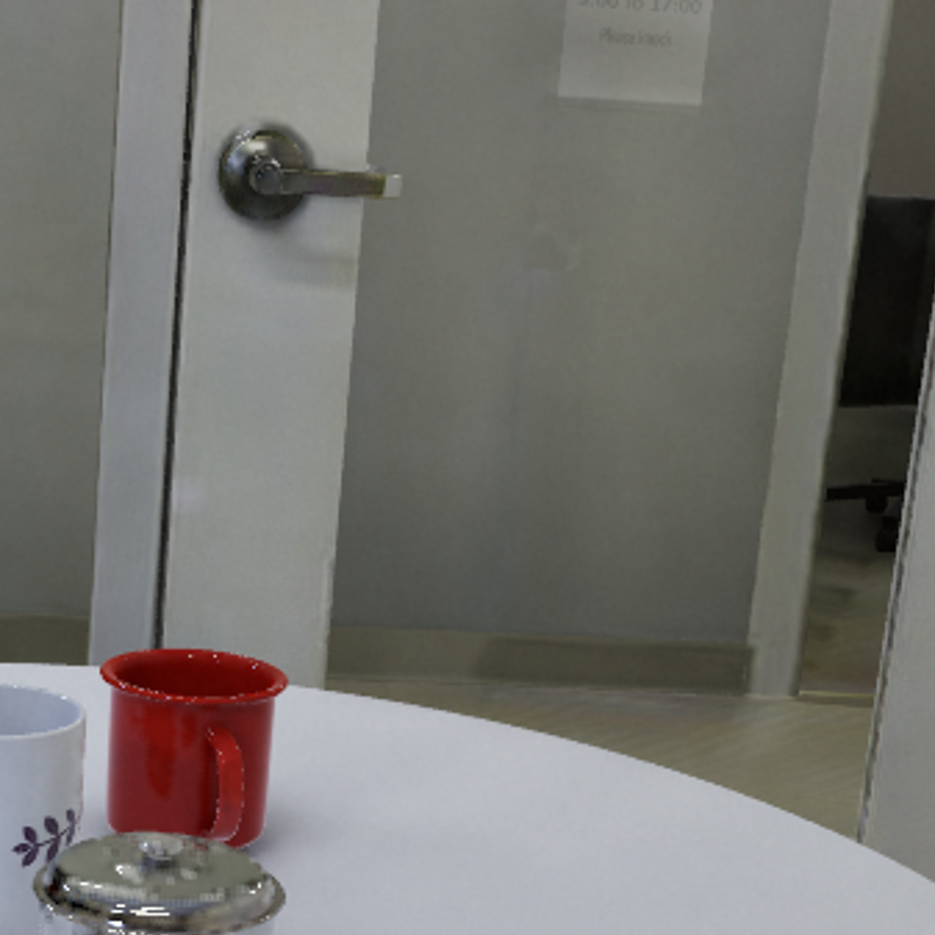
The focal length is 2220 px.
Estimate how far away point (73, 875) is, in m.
0.822
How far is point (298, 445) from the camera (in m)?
2.191
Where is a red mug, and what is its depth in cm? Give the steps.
Location: (187, 706)
Opposite edges: (108, 733), (271, 755)
Apparent size = √((271 - 108)² + (755 - 733)²) = 164 px
Actual size ≈ 8.0 cm
Distance from the camera = focal length · actual size / apparent size = 2220 · 8.0 / 164 = 108.3 cm
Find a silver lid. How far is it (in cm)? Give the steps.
Location: (162, 875)
Opposite edges: (33, 885), (276, 885)
Apparent size = 276 - 33 = 243 px
Actual size ≈ 9.2 cm
Distance from the camera = focal length · actual size / apparent size = 2220 · 9.2 / 243 = 84.0 cm
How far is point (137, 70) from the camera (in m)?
2.082
